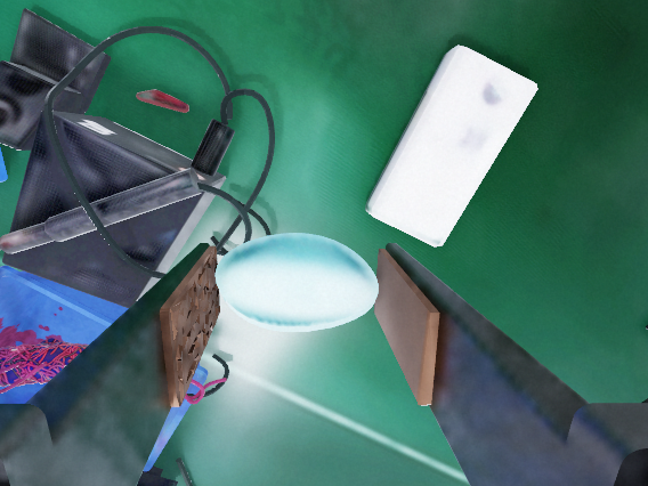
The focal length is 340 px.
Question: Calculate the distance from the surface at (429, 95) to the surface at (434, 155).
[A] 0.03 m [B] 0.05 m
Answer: B

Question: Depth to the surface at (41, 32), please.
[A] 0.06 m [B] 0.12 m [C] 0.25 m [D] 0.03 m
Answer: C

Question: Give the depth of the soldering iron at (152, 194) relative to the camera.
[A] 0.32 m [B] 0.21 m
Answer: B

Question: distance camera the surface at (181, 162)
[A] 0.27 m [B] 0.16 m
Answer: A

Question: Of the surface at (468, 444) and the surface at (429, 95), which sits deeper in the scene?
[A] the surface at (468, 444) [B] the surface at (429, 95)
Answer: B

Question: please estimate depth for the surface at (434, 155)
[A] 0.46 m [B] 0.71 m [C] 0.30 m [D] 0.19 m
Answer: C

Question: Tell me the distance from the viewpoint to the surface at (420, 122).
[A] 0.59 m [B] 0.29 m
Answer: B

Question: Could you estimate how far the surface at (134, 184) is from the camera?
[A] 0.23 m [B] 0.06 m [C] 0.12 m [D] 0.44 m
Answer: A

